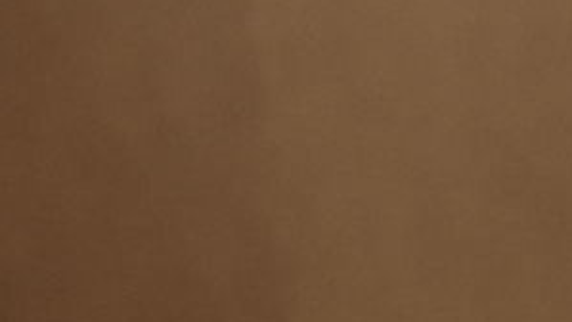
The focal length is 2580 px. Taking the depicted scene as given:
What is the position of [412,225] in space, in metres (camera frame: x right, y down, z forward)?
(0.014, 0.007, 0.284)

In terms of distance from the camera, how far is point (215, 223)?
28.0cm

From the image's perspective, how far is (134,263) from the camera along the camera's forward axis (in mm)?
281

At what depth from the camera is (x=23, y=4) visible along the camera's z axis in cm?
26.3

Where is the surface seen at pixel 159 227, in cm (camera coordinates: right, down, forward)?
(-1.4, 0.7, 27.9)

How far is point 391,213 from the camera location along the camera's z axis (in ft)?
0.926

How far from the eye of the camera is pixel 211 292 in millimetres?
284

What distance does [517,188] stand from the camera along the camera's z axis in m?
0.283

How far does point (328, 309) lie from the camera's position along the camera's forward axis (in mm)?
288

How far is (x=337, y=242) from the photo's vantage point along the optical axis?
0.283 metres

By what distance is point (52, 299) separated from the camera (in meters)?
0.282

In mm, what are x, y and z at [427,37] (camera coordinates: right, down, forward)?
(15, -13, 272)
